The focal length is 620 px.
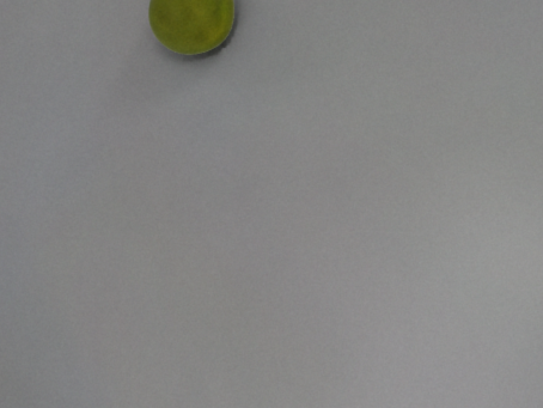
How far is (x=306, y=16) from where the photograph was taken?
523mm

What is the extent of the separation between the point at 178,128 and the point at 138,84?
0.058 m

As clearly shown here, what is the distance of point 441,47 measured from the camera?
49.5cm

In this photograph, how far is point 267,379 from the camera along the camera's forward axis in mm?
470

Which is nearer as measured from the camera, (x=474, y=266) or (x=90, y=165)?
(x=474, y=266)

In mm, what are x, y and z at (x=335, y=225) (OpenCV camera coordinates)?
(50, 17, 483)

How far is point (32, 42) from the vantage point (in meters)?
0.569

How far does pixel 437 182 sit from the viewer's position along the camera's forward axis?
475mm

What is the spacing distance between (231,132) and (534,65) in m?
0.248

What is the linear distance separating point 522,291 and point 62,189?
379 millimetres

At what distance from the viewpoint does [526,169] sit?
0.464m

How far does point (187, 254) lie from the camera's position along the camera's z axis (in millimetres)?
501

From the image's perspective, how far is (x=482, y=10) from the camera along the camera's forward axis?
19.49 inches

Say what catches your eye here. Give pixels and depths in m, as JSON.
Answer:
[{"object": "green pear", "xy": [193, 5], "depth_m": 0.473}]

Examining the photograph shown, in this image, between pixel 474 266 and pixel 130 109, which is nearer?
pixel 474 266

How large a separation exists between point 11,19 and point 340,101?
1.053ft

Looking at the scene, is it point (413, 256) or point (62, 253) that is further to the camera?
point (62, 253)

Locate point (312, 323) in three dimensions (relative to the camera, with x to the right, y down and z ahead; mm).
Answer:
(31, 91, 472)
